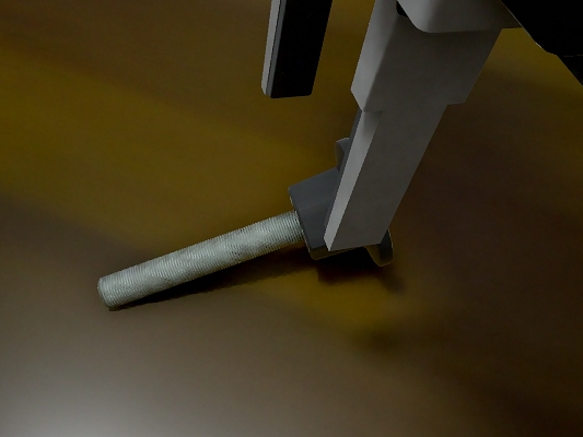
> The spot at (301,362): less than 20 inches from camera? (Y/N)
Y
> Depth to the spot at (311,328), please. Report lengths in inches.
7.8 inches
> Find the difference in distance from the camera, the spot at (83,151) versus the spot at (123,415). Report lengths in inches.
2.3 inches
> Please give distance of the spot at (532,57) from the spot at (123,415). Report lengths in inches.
8.2 inches
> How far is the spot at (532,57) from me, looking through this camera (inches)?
10.9 inches
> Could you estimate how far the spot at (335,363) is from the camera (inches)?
7.5 inches
